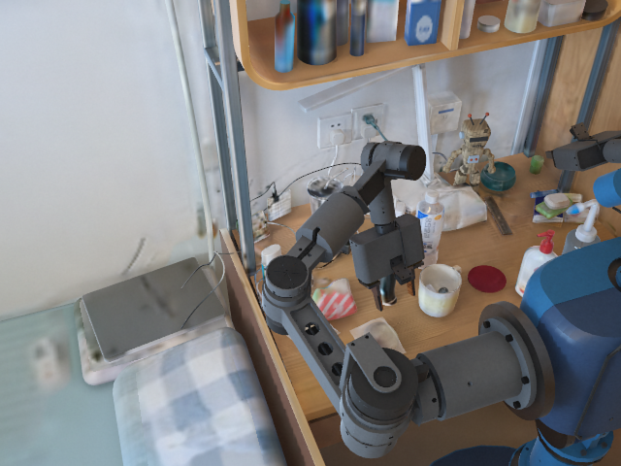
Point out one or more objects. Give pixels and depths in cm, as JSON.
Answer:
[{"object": "white mug", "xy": [430, 275], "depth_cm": 149.4}, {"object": "red striped packet", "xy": [331, 297], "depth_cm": 149.1}, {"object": "closed laptop", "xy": [156, 319], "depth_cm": 159.5}]

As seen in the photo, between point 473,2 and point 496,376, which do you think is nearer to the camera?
point 496,376

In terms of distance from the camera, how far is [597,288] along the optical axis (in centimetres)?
93.2

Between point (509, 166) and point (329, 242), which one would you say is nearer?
point (329, 242)

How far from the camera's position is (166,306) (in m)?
1.625

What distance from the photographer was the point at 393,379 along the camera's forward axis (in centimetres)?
86.0

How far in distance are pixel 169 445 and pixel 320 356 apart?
43.8 centimetres

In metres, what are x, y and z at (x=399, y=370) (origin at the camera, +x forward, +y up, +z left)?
(0.866, -0.171, -0.111)

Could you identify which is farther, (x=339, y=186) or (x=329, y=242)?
(x=339, y=186)

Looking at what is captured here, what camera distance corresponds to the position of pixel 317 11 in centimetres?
118.5

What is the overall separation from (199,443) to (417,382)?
583mm

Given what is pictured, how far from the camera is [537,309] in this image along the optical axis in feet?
3.046

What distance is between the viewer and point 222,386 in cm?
137.8

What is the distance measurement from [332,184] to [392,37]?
41.6 cm

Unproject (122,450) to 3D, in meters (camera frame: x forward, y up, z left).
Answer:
(1.308, -0.410, 0.354)

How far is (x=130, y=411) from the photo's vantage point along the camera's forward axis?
53.25 inches

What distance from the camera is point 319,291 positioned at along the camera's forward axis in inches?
59.16

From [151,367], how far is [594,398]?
0.860m
